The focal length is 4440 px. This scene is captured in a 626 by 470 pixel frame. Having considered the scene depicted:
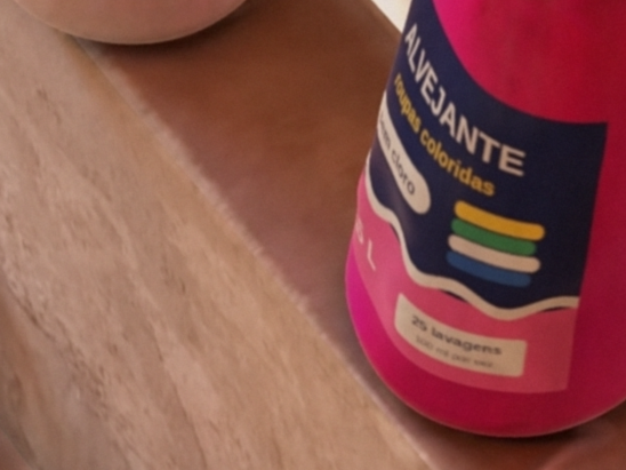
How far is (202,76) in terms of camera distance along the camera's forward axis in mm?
1512

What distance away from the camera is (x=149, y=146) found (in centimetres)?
149.8

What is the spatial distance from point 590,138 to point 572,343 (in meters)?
0.10

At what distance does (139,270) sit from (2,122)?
3.80 inches

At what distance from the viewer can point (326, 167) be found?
4.885 ft

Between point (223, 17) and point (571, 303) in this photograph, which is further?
point (223, 17)

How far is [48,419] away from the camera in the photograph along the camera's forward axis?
169.9 cm

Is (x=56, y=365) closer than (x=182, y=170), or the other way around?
(x=182, y=170)

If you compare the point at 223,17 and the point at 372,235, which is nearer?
the point at 372,235

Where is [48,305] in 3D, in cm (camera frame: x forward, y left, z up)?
(164.9, 9.8, -2.6)

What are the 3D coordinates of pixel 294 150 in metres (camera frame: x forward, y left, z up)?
(1.493, 0.006, 0.028)

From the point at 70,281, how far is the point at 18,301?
0.06 metres

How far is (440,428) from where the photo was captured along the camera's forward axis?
4.656ft

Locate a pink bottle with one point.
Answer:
(530,54)

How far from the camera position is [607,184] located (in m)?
1.32

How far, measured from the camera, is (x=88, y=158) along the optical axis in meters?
1.55

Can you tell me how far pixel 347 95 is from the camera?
1511 millimetres
